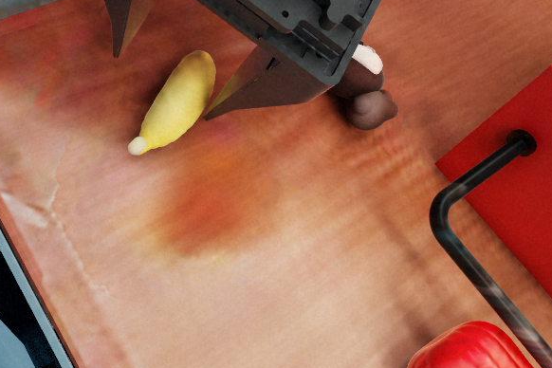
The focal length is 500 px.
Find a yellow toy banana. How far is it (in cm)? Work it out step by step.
Position in the image: (168, 104)
Opposite edges: (157, 96), (196, 120)
Apparent size = √((196 - 157)² + (120 - 96)²) = 46 px
Actual size ≈ 2.2 cm
Depth = focal length × actual size / apparent size = 500 × 2.2 / 46 = 23.9 cm
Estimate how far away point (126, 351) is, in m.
0.195
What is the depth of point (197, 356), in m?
0.200
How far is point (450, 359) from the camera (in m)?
0.184
